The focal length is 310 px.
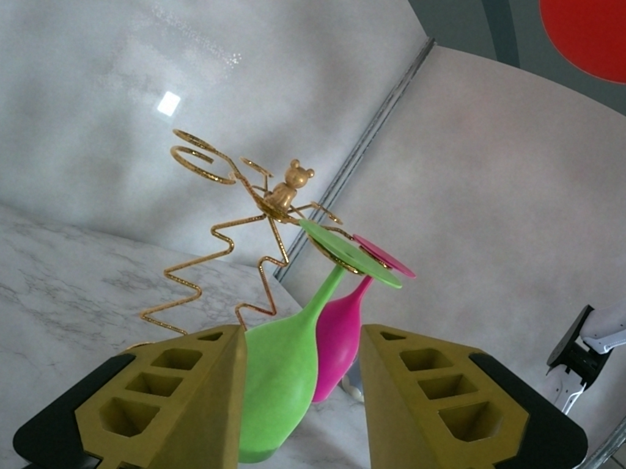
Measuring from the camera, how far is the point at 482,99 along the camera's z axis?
733 millimetres

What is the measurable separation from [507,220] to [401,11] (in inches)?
26.10

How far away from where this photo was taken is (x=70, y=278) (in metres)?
0.391

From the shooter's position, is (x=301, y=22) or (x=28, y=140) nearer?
(x=28, y=140)

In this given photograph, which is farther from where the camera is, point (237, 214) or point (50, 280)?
point (237, 214)

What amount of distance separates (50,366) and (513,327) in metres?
0.839

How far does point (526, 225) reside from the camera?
0.612 meters

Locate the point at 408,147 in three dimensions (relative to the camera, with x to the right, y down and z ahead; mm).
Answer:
(278, -255, 850)

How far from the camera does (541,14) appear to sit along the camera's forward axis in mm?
63

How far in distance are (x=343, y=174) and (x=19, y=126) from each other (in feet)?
2.748

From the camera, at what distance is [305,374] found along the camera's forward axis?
0.183 m

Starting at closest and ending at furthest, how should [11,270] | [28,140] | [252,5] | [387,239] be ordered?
[11,270] → [28,140] → [252,5] → [387,239]

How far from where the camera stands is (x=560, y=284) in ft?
1.747

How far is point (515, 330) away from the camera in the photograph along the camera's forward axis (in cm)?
57.5

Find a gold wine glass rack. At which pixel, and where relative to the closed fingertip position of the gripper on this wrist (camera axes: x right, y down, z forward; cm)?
(276, 203), offset (-3.2, -6.0, 18.8)

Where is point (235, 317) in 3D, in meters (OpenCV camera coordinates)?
(-0.164, 0.174, 0.620)

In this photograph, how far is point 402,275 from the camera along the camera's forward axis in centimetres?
77.9

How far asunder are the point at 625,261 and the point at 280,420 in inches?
30.47
